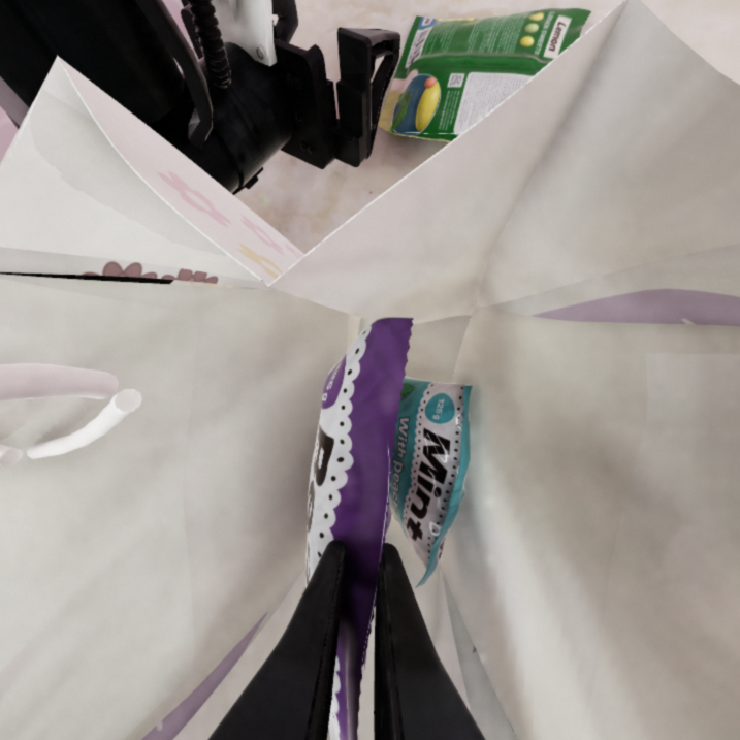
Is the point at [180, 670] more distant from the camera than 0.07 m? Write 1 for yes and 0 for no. 1
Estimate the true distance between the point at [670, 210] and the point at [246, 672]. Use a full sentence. From the point at [670, 210] to the point at [246, 672] it is 0.220 m.
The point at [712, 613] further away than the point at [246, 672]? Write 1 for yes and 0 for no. 0
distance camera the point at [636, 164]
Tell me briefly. The scene depth at the point at [636, 164] is 0.049 m.
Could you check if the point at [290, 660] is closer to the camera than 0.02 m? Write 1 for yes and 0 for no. 0
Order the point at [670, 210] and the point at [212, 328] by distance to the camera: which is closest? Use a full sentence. Of the point at [670, 210] and the point at [212, 328], the camera is closer to the point at [670, 210].
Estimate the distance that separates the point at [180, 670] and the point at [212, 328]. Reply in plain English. Straight-line distance, the point at [180, 670] to the point at [212, 328]: 0.129 m.
